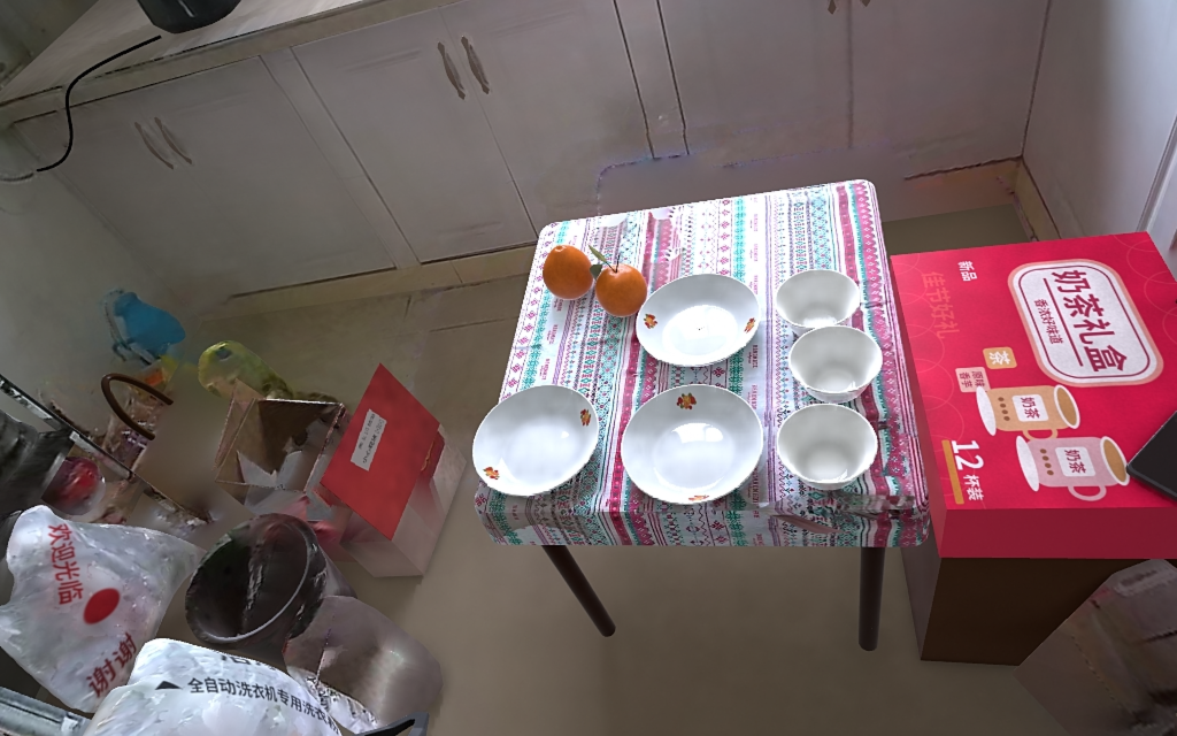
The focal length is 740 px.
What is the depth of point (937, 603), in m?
1.046
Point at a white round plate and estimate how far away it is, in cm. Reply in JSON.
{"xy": [720, 427], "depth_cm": 95.5}
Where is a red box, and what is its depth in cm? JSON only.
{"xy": [384, 488], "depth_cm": 147.5}
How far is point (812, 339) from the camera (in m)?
0.950
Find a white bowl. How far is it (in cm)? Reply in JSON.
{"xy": [824, 441], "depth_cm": 89.3}
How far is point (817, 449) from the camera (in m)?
0.893
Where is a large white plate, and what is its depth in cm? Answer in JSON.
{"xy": [516, 441], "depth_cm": 102.8}
